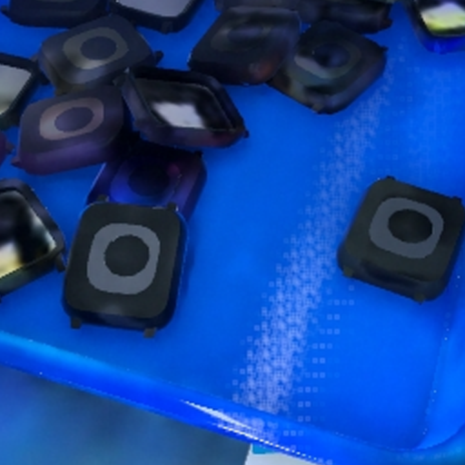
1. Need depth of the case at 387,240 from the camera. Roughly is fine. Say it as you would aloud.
Twenty-nine centimetres.
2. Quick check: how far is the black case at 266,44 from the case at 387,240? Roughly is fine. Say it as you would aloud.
Ten centimetres.
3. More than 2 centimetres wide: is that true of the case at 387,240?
Yes.
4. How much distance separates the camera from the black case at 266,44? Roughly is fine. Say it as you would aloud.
Thirty-four centimetres.
